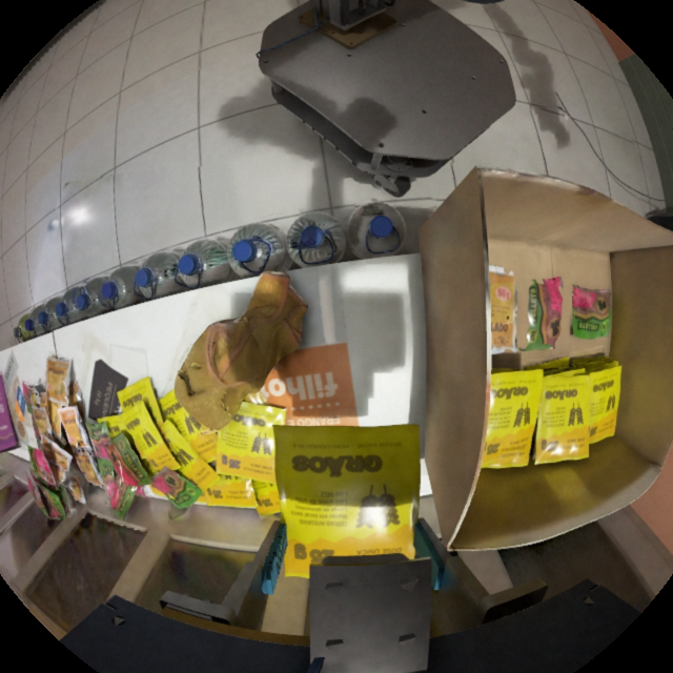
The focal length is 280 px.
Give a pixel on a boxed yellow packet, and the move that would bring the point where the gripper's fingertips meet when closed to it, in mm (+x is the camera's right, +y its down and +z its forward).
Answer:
(561, 409), offset (255, -30, 115)

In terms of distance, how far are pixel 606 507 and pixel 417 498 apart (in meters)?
0.249

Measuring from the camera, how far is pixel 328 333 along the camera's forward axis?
12.07 inches

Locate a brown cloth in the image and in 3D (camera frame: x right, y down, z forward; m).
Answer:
(270, 323), at (-0.067, -0.013, 0.284)

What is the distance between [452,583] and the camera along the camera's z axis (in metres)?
0.079

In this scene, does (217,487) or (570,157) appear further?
(570,157)

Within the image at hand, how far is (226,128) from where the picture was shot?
0.812m

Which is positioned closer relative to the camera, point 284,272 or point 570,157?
point 284,272

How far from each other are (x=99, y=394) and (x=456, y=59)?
102.0cm

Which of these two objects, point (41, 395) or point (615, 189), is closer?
point (41, 395)

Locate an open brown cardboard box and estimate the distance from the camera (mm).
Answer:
(608, 232), 189 mm

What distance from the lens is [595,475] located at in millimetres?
201

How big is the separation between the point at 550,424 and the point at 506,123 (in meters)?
1.160

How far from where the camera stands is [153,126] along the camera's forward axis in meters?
0.792

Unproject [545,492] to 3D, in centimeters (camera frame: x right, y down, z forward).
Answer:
(22.1, 16.5, 21.1)

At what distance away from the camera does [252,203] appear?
891 mm

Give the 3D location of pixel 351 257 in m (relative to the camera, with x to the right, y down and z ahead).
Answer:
(0.051, -0.268, 0.931)

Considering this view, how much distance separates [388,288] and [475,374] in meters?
0.160

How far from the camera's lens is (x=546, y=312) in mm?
283

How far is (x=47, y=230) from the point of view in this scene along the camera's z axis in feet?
2.937
